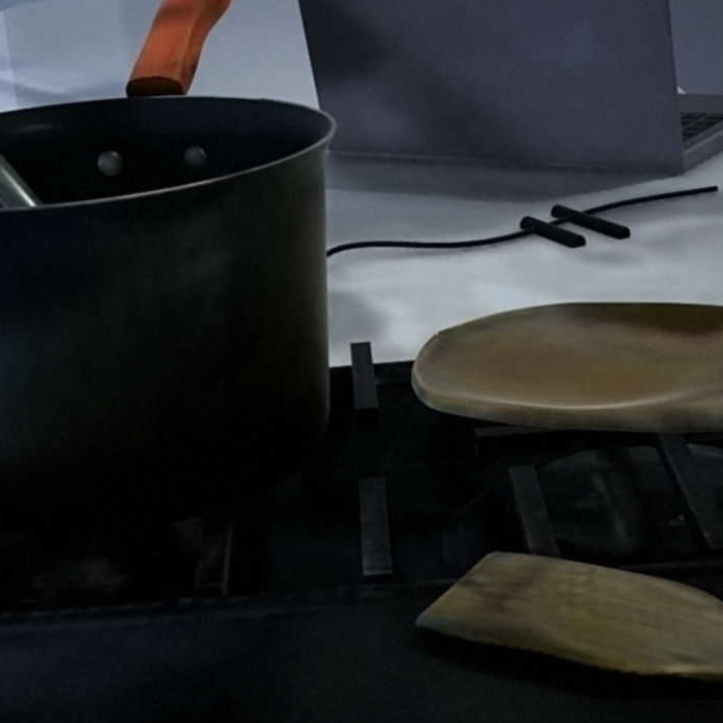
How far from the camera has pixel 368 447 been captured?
808 millimetres

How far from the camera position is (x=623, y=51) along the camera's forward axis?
1185 millimetres

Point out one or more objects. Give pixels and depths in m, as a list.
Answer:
- wooden spatula (682, 641): 0.516 m
- wooden spoon (556, 377): 0.322 m

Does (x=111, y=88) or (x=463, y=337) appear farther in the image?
(x=111, y=88)

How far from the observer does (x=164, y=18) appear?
30.68 inches

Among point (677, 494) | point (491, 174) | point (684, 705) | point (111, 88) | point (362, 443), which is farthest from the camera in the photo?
point (111, 88)

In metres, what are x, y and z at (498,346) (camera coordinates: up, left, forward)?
(0.003, -0.027, 0.338)

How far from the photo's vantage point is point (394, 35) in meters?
1.280

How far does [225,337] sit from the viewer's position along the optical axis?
23.88 inches

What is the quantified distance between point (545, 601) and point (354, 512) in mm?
221

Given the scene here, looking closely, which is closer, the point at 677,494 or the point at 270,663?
the point at 270,663

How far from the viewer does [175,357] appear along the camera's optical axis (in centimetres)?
59.8

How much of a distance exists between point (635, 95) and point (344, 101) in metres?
0.246

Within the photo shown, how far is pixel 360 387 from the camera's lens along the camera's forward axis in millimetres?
757

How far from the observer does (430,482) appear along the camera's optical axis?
781 mm

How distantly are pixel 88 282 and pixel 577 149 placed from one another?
2.358 feet

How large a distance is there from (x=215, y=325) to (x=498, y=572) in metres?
0.132

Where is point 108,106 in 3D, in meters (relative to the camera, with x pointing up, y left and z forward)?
(0.110, 0.109, 0.745)
